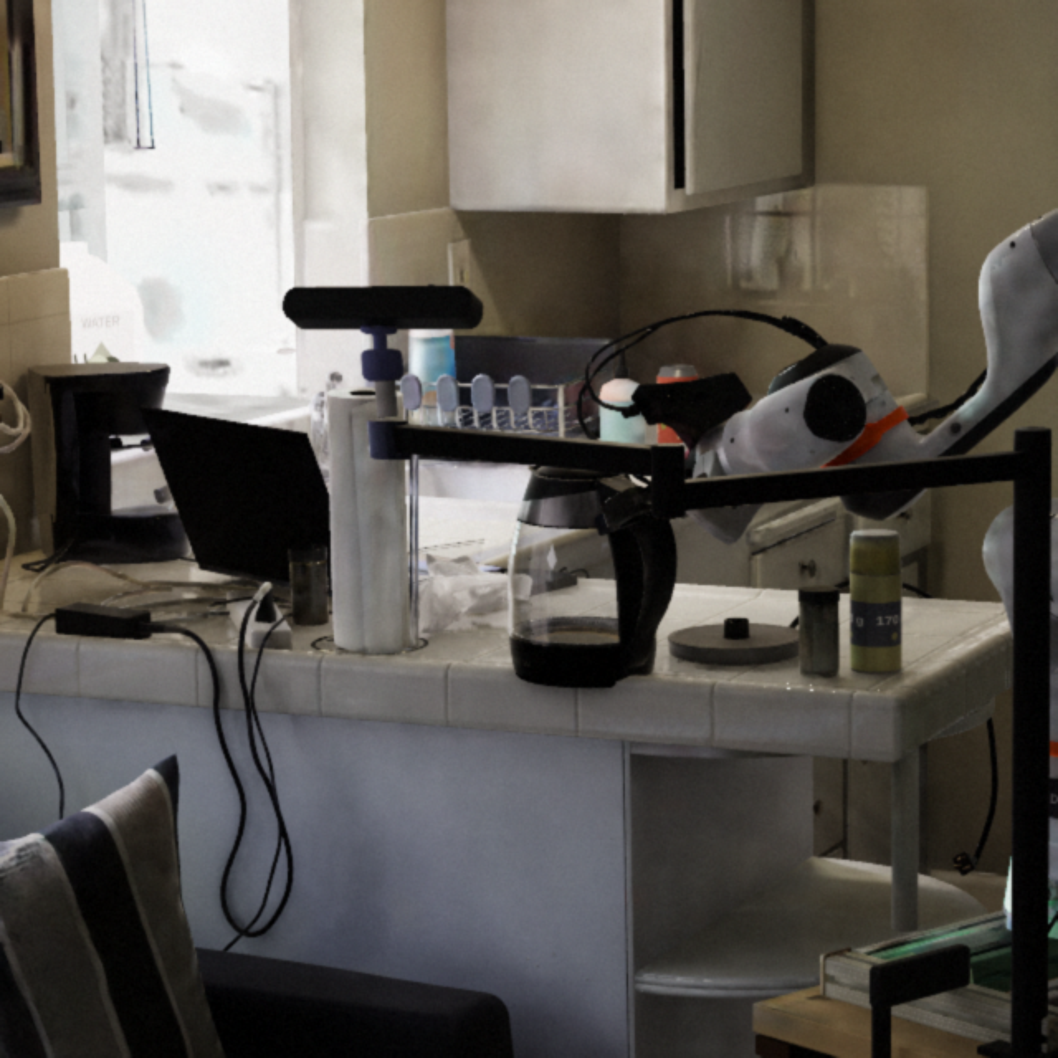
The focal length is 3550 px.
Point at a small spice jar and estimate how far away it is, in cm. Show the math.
Position in the image: (814, 633)
Opposite edges: (819, 605), (819, 679)
Size in the image = 679 - 605 = 74 px
Physical size ~ 7.9 cm
Depth = focal length * physical size / size in the image = 3550 * 7.9 / 74 = 379.0 cm
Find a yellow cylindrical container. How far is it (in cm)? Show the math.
Position in the image: (876, 619)
Opposite edges: (876, 575), (876, 674)
Size in the image = 674 - 575 = 99 px
Physical size ~ 10.6 cm
Depth = focal length * physical size / size in the image = 3550 * 10.6 / 99 = 380.1 cm
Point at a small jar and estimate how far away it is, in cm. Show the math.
Position in the image: (313, 574)
Opposite edges: (307, 544), (310, 626)
Size in the image = sqrt((310 - 307)**2 + (626 - 544)**2) = 82 px
Physical size ~ 9.5 cm
Depth = focal length * physical size / size in the image = 3550 * 9.5 / 82 = 411.3 cm
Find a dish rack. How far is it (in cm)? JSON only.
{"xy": [450, 395], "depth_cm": 538.9}
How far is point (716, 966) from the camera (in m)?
3.827
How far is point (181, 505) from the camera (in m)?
4.408
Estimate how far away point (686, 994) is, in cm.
378.5
